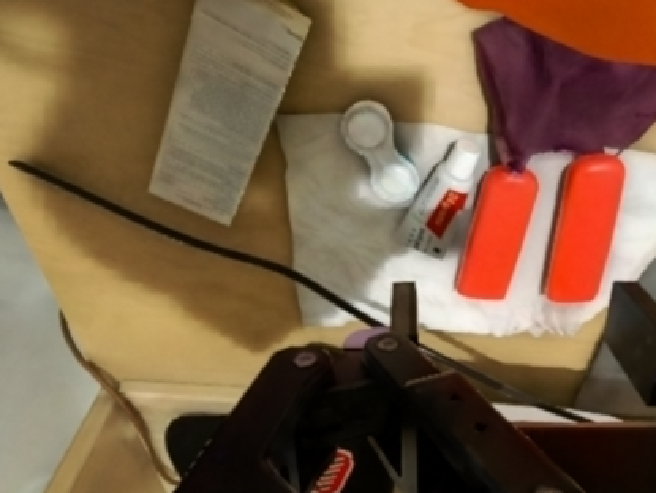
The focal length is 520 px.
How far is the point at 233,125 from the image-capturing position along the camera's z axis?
0.310 metres

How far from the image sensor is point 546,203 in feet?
1.115

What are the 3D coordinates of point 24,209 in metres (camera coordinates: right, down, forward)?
(-0.203, -0.019, 0.413)

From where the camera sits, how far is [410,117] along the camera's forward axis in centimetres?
32.4

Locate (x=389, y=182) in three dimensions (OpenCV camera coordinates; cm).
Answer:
(4.6, -3.7, 33.3)

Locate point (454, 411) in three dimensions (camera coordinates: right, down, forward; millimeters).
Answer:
(23, 29, 85)

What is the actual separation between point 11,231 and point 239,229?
0.923 metres

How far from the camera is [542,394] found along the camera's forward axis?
0.462m

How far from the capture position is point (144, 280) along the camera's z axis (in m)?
0.440

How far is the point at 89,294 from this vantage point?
1.502ft

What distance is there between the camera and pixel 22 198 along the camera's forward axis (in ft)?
1.335

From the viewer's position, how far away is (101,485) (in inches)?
19.08

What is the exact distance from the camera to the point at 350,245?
0.386m
